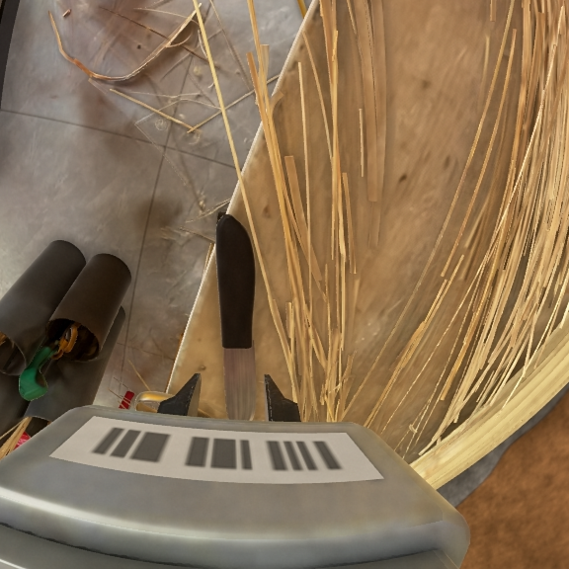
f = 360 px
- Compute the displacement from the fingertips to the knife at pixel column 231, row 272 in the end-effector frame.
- Left by 0.2 centimeters, then up by 4.0 centimeters, then forward by 4.9 centimeters.
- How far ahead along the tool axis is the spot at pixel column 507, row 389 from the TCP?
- 8.0 centimeters.
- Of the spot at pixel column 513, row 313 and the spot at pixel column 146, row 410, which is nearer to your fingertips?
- The spot at pixel column 146, row 410.
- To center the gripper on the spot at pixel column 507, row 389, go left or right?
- Right.
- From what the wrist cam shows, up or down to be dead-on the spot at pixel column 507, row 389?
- Down.
